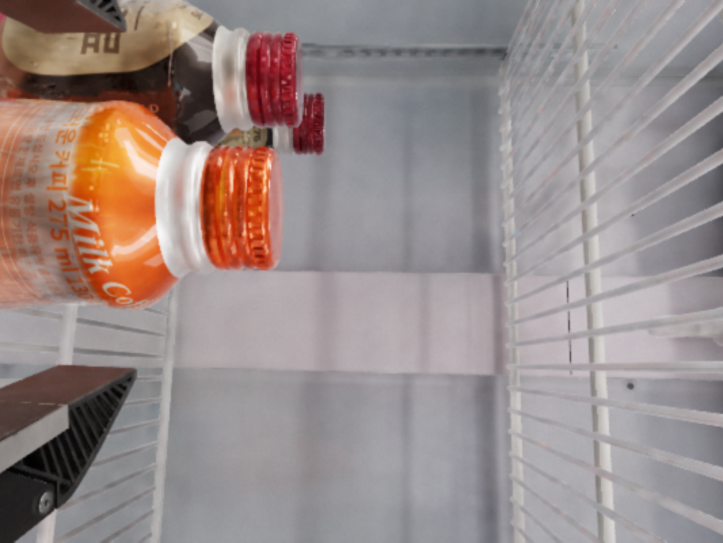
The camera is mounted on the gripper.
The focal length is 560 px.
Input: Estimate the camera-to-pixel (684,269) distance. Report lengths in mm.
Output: 205 millimetres.
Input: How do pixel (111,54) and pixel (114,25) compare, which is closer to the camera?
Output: Pixel (114,25).
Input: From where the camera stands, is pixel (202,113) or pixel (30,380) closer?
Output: Pixel (30,380).
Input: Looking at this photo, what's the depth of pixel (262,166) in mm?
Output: 158 millimetres.
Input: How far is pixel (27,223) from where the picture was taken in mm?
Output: 142 millimetres.
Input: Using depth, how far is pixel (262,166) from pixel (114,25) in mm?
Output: 57 millimetres.
